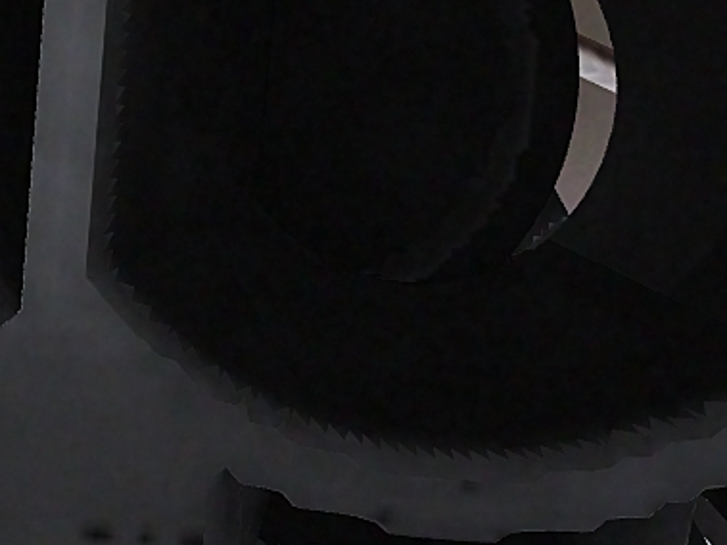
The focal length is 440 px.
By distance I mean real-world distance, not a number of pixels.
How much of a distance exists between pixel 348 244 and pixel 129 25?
0.055 meters

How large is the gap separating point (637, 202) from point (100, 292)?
0.222ft

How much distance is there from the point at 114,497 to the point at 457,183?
62mm

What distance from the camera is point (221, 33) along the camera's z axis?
0.048 m

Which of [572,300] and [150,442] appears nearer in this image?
[150,442]

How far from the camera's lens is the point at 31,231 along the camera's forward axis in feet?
0.106

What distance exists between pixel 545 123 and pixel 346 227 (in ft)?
0.133

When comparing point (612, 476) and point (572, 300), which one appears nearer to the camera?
point (612, 476)

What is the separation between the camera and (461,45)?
0.071 m

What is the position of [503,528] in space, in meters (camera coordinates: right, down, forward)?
(0.010, 0.017, 0.038)

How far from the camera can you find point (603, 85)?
11.3cm

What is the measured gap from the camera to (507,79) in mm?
72

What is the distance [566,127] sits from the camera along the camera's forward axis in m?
0.075

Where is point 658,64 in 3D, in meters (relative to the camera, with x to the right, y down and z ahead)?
(0.046, -0.033, 0.061)

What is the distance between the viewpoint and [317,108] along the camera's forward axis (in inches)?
2.93

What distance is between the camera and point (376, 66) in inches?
2.83

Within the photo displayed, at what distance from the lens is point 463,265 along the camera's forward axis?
8.2cm

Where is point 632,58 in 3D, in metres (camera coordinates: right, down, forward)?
(0.046, -0.037, 0.067)

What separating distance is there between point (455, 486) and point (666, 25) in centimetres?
6.7
